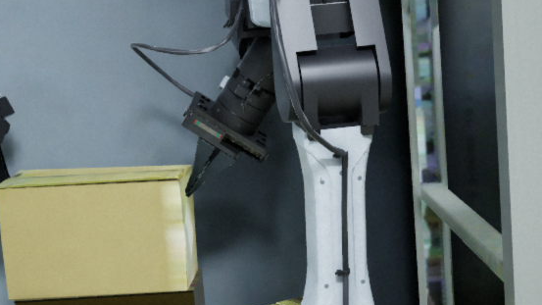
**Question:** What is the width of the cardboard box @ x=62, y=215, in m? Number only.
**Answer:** 0.15

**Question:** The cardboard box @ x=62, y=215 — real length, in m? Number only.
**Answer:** 0.22

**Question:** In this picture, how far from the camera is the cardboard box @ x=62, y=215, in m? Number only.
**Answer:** 1.30

